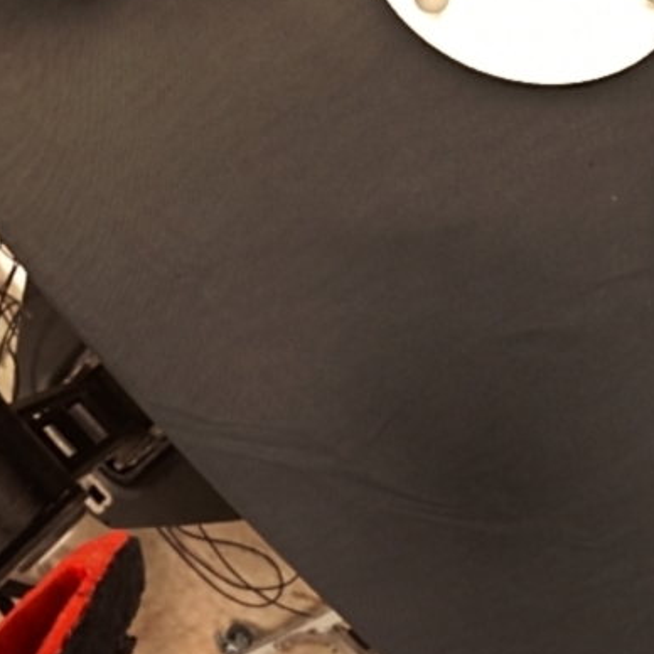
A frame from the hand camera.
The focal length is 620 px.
[request] From the camera, how far is the spot at (563, 607)?
Options: 448 mm | 288 mm
[reply] 288 mm
[request] camera to the spot at (627, 514) distance pls
Options: 269 mm | 167 mm | 65 mm | 104 mm
[reply] 269 mm
[request] Where along the depth axis is the spot at (59, 22), counting from the camera?
Options: 514 mm | 269 mm
[reply] 269 mm
[request] Work out how far the spot at (381, 348) is from the camera's viewpoint.
Options: 59 mm | 597 mm | 277 mm | 128 mm
[reply] 277 mm
[request] How much distance separates the camera from the spot at (450, 337)?
Options: 564 mm | 269 mm
[reply] 269 mm
[request] Range to the spot at (36, 2)?
Options: 269 mm | 135 mm | 190 mm | 96 mm
[reply] 269 mm
[request] Depth reading at the spot at (282, 577)?
Options: 2435 mm | 4266 mm | 1390 mm | 7474 mm
[reply] 1390 mm
